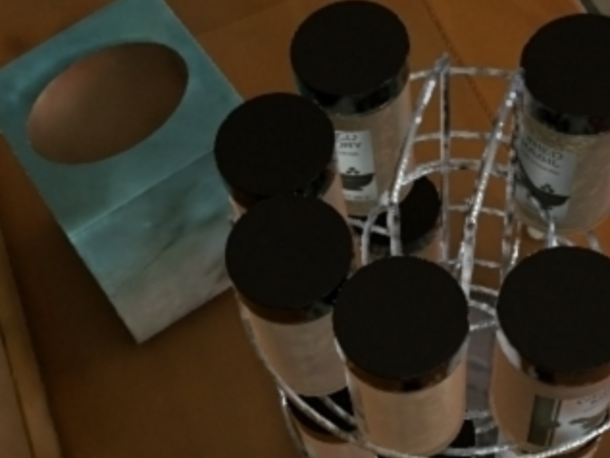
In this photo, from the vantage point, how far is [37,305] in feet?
2.10

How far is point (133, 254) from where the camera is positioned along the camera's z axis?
1.806ft

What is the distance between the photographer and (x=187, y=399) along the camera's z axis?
1.974 ft

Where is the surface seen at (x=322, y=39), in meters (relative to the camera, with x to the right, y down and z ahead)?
(0.006, -0.070, 0.414)

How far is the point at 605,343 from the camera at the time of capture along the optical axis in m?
0.34

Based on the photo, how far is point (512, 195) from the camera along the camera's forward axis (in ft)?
1.45

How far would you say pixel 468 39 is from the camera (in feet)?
2.30

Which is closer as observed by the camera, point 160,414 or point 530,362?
point 530,362

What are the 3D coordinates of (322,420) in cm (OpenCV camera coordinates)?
(0.7, 7.2, 40.7)

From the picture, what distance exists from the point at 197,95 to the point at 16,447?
0.647 ft

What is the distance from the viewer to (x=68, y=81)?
598 mm

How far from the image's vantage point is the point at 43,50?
56.5cm

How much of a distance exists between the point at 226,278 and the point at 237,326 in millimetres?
28

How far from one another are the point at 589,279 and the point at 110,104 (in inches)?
13.95

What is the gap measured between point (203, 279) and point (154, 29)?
0.14 metres

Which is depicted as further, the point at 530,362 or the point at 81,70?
the point at 81,70
